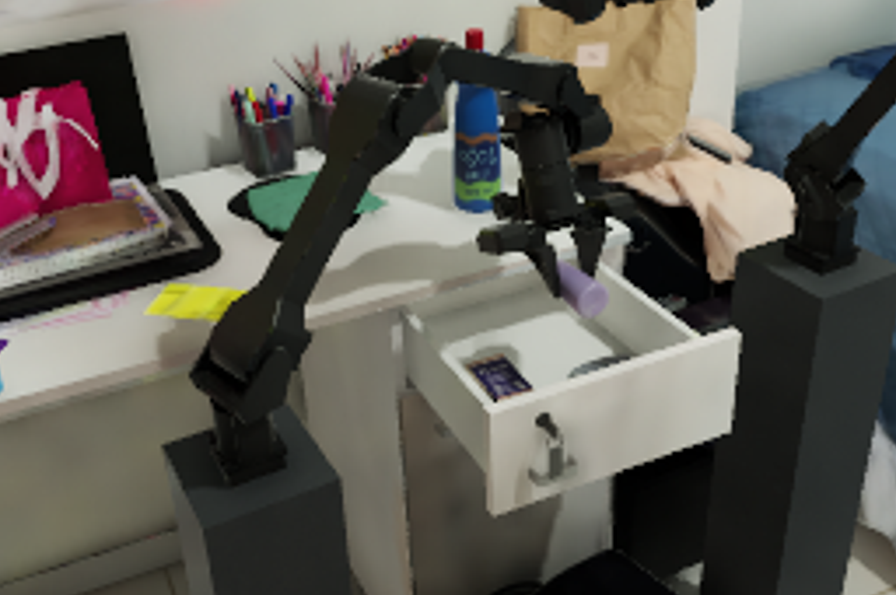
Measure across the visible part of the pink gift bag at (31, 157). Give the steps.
Real size ≈ 16.1 cm
Endpoints: (17, 98), (45, 213)
Apparent size = √((45 − 17)² + (213 − 98)²) = 118 px
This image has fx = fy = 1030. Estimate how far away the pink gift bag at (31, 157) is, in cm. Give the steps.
Depth = focal length × real size ÷ apparent size = 1030 × 16.1 ÷ 118 = 140.5 cm
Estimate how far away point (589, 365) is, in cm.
133.9
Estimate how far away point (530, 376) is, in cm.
136.0
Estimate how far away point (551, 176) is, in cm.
116.2
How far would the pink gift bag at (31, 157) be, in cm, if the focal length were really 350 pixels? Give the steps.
Depth = focal length × real size ÷ apparent size = 350 × 16.1 ÷ 118 = 47.8 cm
